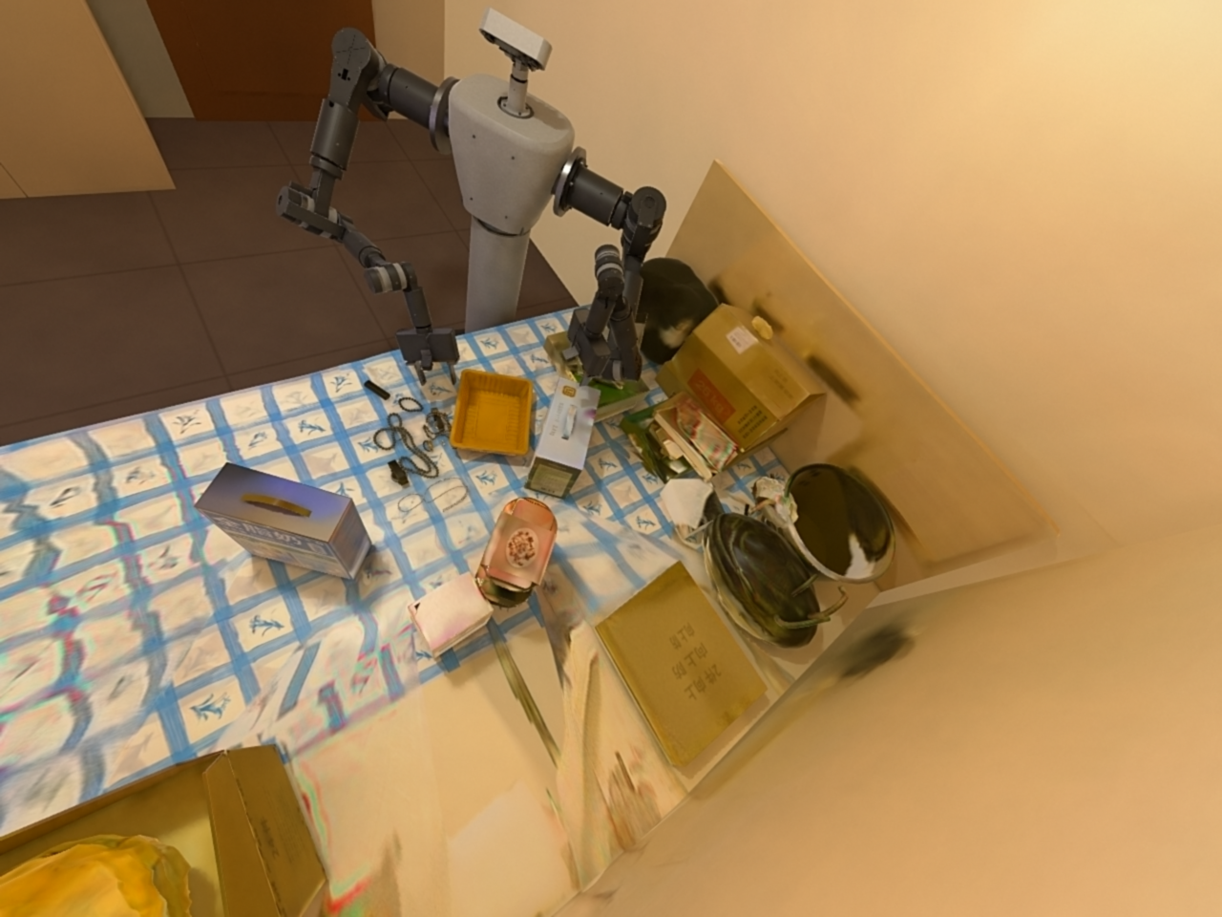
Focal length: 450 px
How long is the instant meal tub at <506, 561>, as best you can tell? I need it in mm. -> 209
would the flat yellow box at <659, 668> be more than 100 mm across
(yes/no) -> Yes
Give me the width of the orange plastic tray, please. I need it in mm. -> 217
How broad is the instant meal tub at <506, 561>? I need it in mm. -> 138
depth from camera for the flat yellow box at <659, 668>
I need it in mm. -> 1134
What's the z-distance of the brown carton at <772, 394> from the camera? I need it in mm. -> 1335
